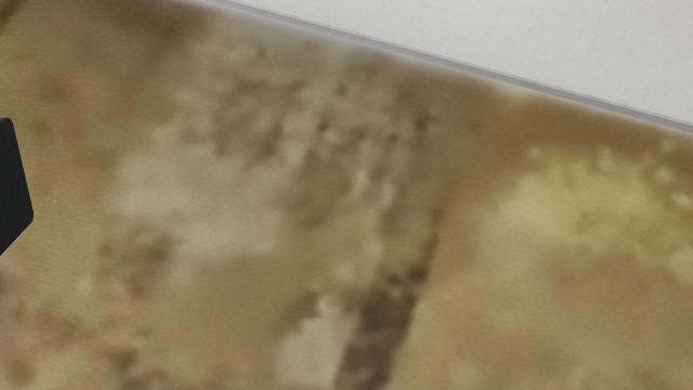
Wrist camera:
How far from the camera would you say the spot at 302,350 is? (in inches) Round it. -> 28
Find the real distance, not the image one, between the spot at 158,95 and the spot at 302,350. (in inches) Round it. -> 13
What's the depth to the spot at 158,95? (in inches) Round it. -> 32
